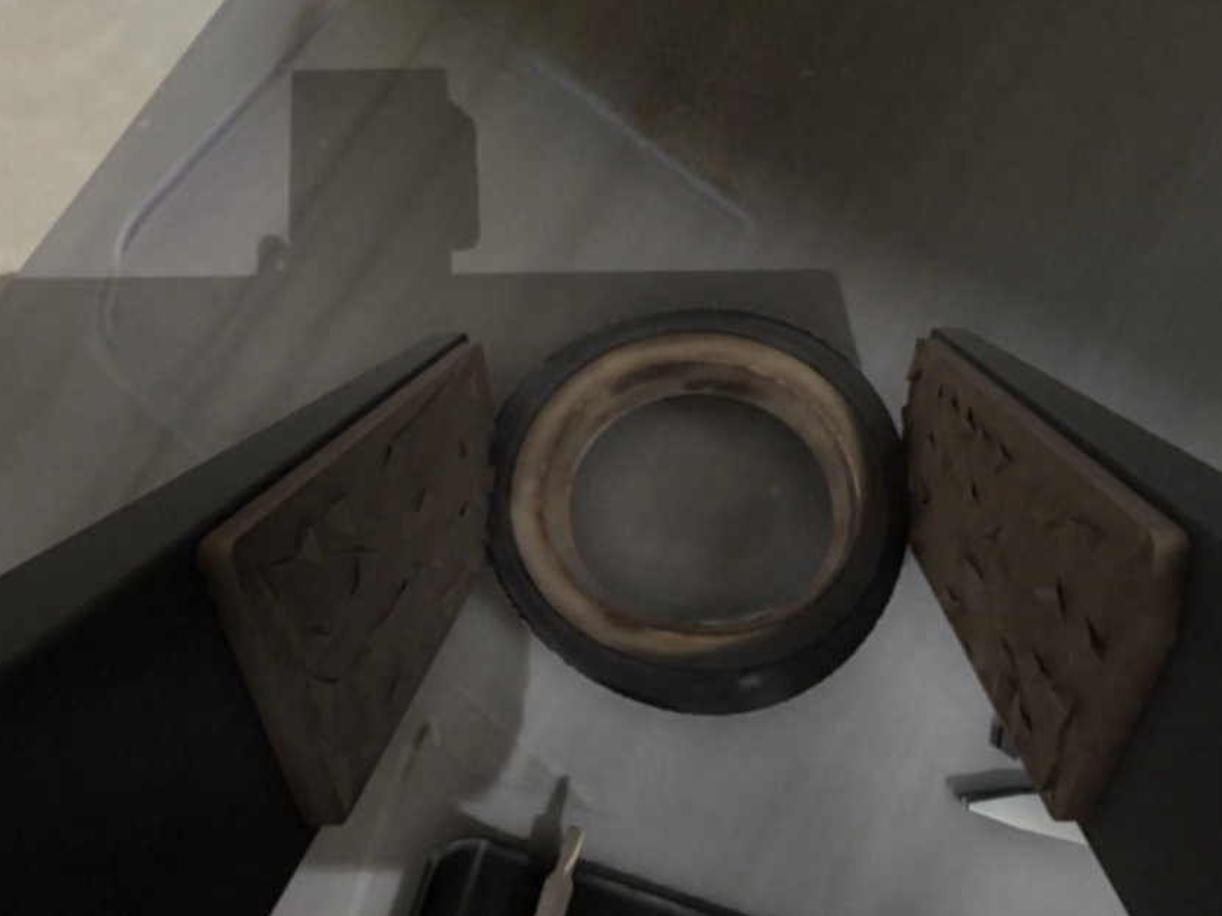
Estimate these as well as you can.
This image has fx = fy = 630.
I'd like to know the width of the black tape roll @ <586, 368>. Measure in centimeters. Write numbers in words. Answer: five centimetres
